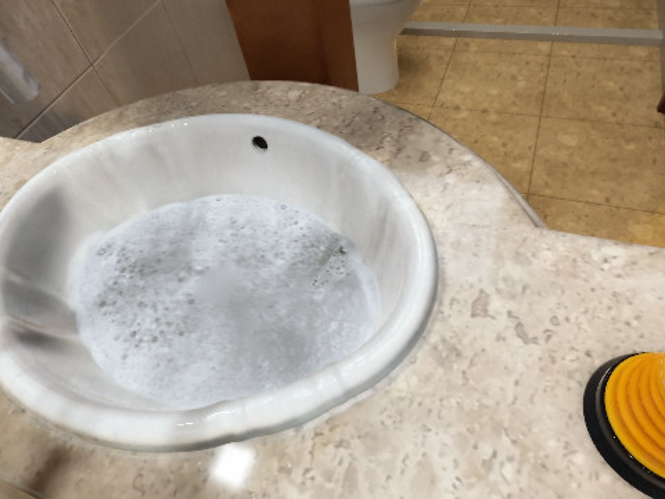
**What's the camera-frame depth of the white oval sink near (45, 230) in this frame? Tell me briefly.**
527 mm.

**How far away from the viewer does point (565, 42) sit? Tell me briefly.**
Somewhere near 1872 mm.

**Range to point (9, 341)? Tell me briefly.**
Point (9, 341) sits about 400 mm away.

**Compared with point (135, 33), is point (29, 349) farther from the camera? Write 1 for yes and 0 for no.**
0

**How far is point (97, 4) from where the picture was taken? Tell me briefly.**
That's 1134 mm.

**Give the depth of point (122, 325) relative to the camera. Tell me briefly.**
501 mm, roughly.

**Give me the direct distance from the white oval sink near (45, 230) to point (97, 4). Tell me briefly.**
About 889 mm.

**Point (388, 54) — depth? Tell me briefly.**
Its depth is about 1745 mm.

